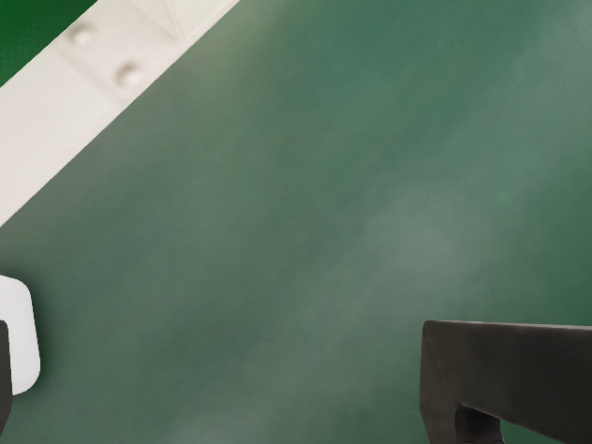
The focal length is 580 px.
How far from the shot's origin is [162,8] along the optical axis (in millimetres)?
181

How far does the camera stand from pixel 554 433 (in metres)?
0.055

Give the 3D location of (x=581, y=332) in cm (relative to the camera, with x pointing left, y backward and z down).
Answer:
(-2.3, -5.1, 0.9)

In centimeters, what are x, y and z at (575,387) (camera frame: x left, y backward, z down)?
(-2.3, -5.2, 1.4)

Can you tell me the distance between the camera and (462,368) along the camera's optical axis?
0.243ft

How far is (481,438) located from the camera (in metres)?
0.077

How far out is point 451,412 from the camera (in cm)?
7.8

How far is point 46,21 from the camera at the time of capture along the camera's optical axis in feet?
0.677

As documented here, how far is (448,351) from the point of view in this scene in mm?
79

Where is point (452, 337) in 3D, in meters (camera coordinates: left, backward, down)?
(-0.020, -0.077, 0.015)

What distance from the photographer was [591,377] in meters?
0.049

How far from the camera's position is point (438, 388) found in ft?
0.273
